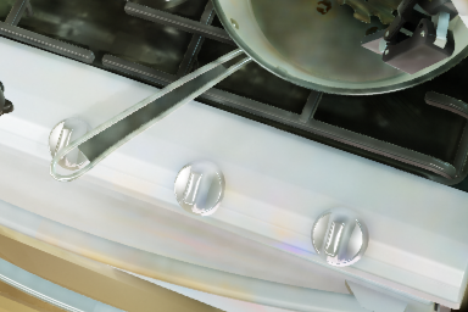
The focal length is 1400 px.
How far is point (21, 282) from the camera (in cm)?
158.7
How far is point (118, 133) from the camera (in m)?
1.166
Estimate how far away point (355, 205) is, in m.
1.202
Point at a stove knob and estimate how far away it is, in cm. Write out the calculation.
Pixel: (339, 243)
Endpoints: (311, 236), (369, 236)
Apparent size = 369 − 311 = 58 px
Actual size ≈ 4.9 cm
Depth = focal length × actual size / apparent size = 1400 × 4.9 / 58 = 118.3 cm
